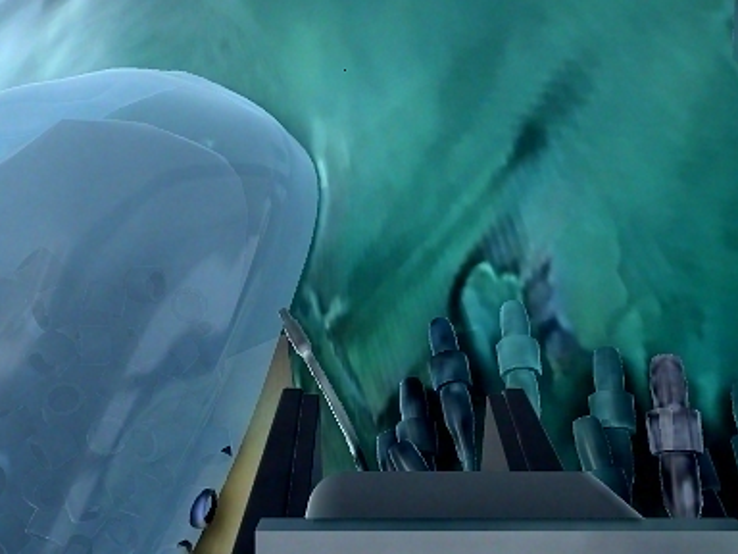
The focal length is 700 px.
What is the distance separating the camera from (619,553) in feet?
0.124

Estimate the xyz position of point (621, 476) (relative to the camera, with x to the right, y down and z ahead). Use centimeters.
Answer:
(7.5, 5.9, 20.8)

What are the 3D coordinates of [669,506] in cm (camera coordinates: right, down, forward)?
(8.4, 6.4, 19.6)

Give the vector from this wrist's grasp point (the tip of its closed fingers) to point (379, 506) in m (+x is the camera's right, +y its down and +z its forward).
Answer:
(-0.006, -0.017, -0.090)

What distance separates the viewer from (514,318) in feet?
0.806

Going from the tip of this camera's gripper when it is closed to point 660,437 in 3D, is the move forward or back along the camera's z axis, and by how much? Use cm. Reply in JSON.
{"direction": "forward", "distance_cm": 6.5}

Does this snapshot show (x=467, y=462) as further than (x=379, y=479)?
Yes

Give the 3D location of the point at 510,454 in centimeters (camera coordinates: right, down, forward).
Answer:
(2.3, 2.9, 11.5)

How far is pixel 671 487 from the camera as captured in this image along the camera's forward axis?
7.73 inches

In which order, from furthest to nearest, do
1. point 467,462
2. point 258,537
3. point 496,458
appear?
point 467,462, point 496,458, point 258,537

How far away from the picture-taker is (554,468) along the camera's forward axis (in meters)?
0.111

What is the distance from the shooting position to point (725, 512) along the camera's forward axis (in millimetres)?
204

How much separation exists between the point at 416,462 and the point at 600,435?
60 mm

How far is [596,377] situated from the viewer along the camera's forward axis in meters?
0.235

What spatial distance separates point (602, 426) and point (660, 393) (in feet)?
0.077

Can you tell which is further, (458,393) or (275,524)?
(458,393)

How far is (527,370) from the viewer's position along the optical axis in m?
0.233

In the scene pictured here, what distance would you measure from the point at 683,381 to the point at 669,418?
0.044ft

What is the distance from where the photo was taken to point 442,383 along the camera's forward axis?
9.72 inches

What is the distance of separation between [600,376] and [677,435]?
38 mm

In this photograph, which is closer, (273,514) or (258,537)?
(258,537)

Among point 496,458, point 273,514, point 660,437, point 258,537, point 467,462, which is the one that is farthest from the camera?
point 467,462

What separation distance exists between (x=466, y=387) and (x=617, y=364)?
0.052 m

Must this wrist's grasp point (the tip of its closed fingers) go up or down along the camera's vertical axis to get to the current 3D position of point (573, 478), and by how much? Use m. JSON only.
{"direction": "up", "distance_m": 0.017}

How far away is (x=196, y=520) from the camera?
26.4cm

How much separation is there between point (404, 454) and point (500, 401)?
0.367 feet

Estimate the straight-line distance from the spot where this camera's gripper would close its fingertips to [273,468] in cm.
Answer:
3.4
